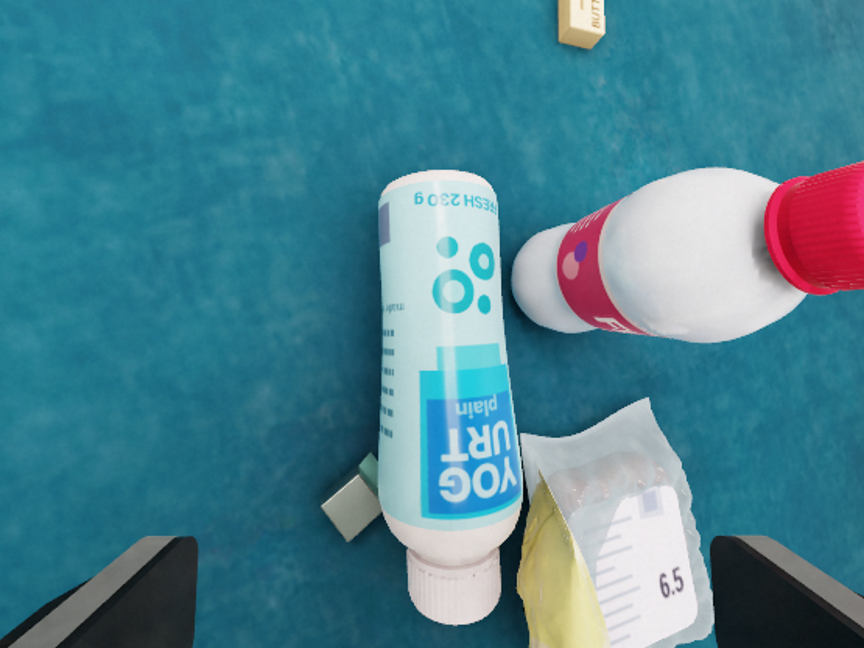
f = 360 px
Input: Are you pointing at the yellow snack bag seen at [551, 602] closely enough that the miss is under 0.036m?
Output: No
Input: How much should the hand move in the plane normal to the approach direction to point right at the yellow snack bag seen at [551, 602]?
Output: Right: 0.040m, then down: 0.056m
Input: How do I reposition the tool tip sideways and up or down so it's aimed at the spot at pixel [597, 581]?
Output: Right: 0.081m, then down: 0.087m
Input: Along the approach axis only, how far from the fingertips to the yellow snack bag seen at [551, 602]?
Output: 0.068m
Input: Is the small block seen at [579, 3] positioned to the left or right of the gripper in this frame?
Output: Right
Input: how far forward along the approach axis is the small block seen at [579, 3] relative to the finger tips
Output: 0.155m
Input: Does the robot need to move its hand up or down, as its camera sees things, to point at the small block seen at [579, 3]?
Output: Up
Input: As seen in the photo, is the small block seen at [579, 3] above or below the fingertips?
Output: Above
